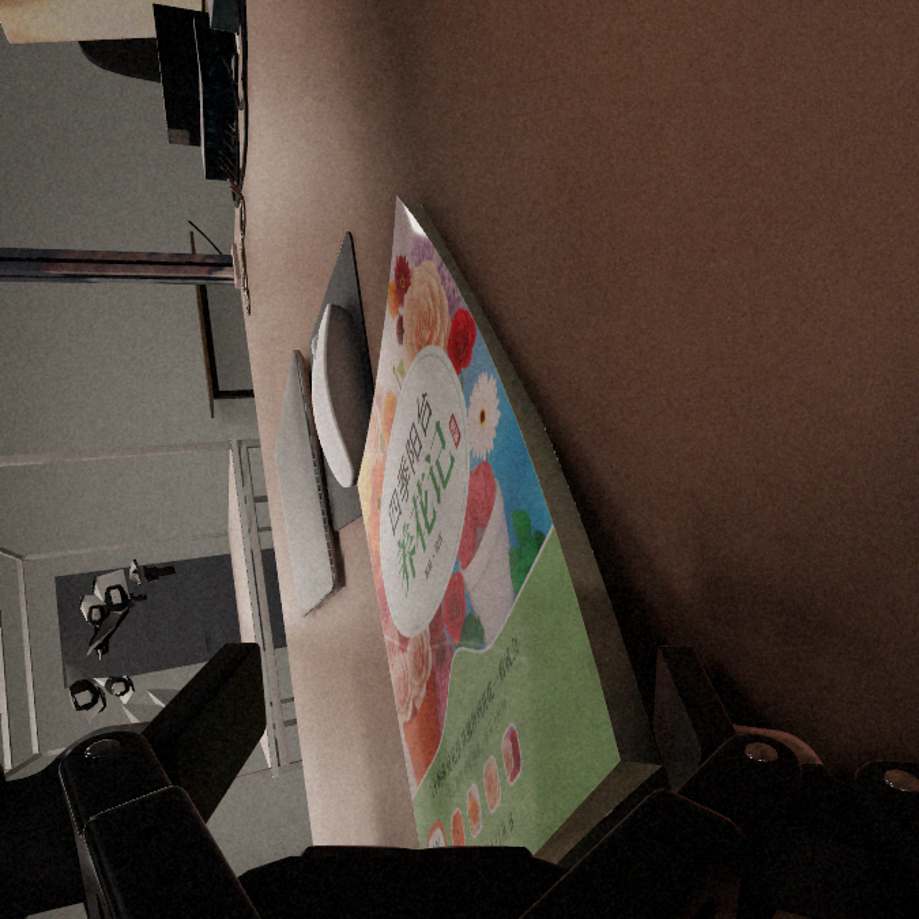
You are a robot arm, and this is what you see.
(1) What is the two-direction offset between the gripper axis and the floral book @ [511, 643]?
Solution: Move the gripper 1.0 centimetres right and 1.1 centimetres down.
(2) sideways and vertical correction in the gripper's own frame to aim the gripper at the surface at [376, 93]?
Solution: The alignment correction needed for the surface at [376, 93] in the gripper frame is 5.7 centimetres left and 18.6 centimetres up.
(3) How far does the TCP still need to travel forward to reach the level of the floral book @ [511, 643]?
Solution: Still 3.1 centimetres.
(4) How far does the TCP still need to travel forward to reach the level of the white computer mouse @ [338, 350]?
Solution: Still 26.1 centimetres.
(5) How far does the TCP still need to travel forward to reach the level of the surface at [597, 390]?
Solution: Still 3.0 centimetres.
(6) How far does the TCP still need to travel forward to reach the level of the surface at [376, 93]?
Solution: Still 21.7 centimetres.
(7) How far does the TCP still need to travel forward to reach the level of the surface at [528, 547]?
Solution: Still 3.0 centimetres.
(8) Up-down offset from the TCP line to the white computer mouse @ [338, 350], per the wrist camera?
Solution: Should be 6.3 centimetres up.
